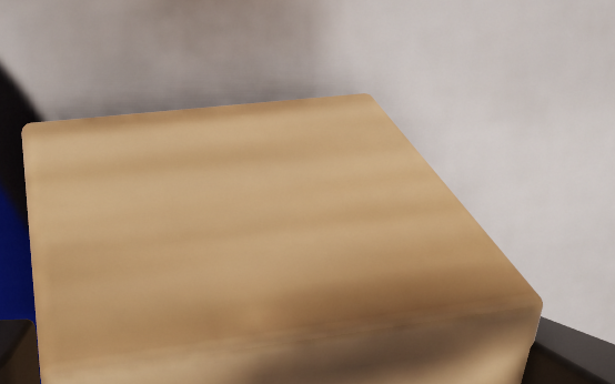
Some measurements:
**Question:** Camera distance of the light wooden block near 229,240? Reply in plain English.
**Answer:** The distance from the camera to the light wooden block near 229,240 is 97 mm.

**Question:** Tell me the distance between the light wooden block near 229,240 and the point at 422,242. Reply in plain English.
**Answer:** The estimated distance from the point at 422,242 to the light wooden block near 229,240 is 21 mm.

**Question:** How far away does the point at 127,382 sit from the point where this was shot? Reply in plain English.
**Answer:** The picture puts the point at 127,382 at a depth of 81 mm.

